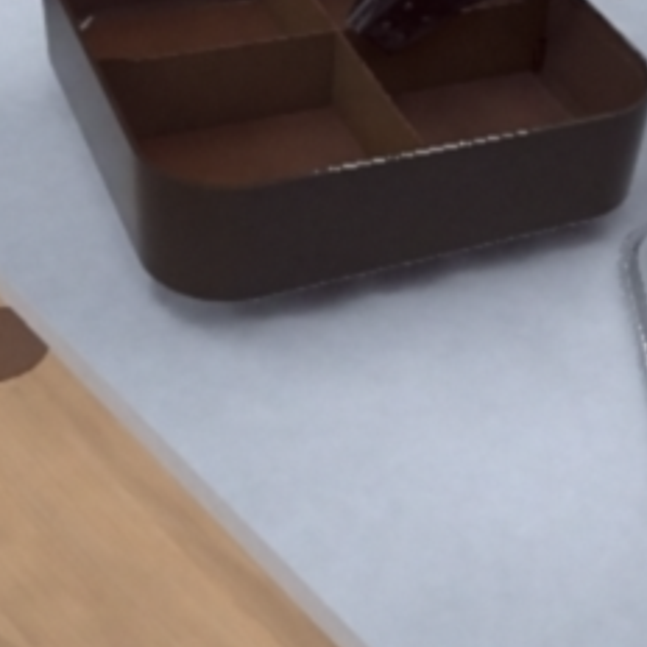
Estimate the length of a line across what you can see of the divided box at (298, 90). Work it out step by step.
Real size ≈ 27.7 cm
Opposite edges: (75, 119), (637, 48)
Size in the image = √((637 - 75)² + (119 - 48)²) = 566 px
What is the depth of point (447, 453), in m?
0.58
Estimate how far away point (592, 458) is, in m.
0.59
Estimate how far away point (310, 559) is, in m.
0.53
